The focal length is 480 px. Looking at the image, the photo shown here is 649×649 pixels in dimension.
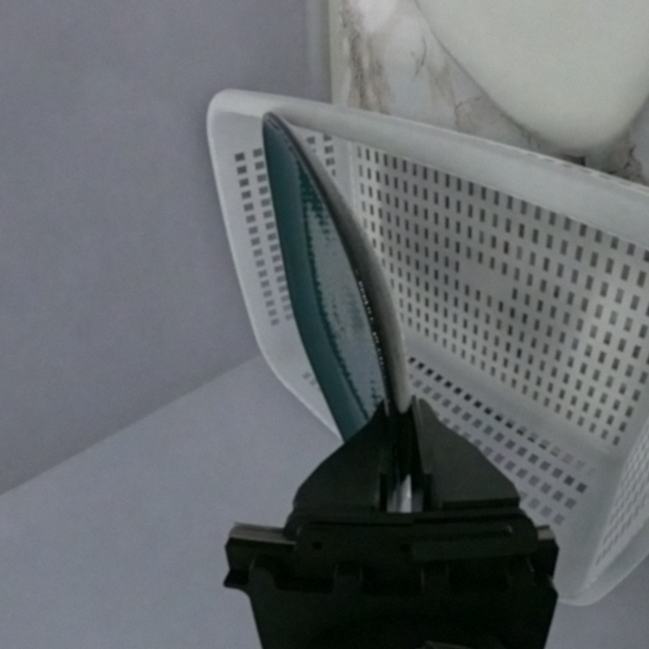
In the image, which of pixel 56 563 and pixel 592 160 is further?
pixel 56 563

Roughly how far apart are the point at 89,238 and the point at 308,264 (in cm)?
17.7

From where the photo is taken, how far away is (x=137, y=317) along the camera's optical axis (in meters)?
0.401

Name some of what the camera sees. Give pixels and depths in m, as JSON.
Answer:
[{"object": "square teal plate", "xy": [359, 373], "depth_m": 0.249}, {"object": "white rectangular basket", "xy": [608, 209], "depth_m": 0.113}]

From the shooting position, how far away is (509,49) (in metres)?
0.141

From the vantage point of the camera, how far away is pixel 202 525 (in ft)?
1.260

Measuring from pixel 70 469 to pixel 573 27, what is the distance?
0.520 meters

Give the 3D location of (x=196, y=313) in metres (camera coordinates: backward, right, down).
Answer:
(-0.438, -0.120, -0.008)

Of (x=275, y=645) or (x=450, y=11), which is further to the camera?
(x=450, y=11)

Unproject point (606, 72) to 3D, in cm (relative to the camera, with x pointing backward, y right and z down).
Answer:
(-12.3, 9.3, -8.2)

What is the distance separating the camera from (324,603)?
4.04 inches

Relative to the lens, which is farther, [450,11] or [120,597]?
[120,597]

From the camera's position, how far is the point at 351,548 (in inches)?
4.10

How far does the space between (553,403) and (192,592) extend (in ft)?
1.034

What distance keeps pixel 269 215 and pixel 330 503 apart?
34.3 centimetres

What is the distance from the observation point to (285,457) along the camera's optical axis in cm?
42.9

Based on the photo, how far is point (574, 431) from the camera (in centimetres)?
30.9

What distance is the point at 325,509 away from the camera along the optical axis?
0.115 meters
